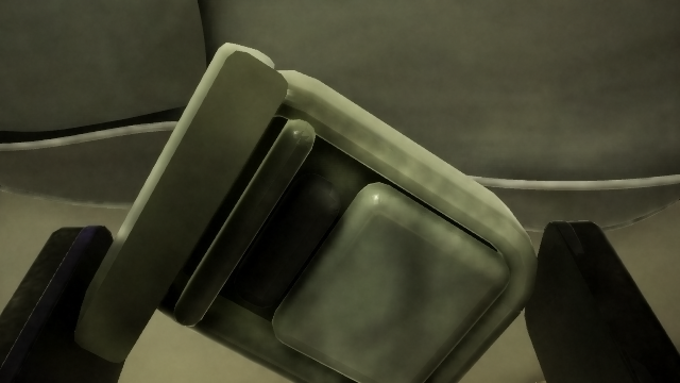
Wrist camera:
Prompt: Is pixel <489, 60> in front of pixel <410, 228>, as seen from the camera? Yes or no?
Response: no

Prompt: depth from camera for pixel <426, 335>
Response: 7.6 centimeters or so.

Prompt: Estimate depth: the small rectangular holder at <293, 214>.
Response: Looks like 6.9 centimeters.

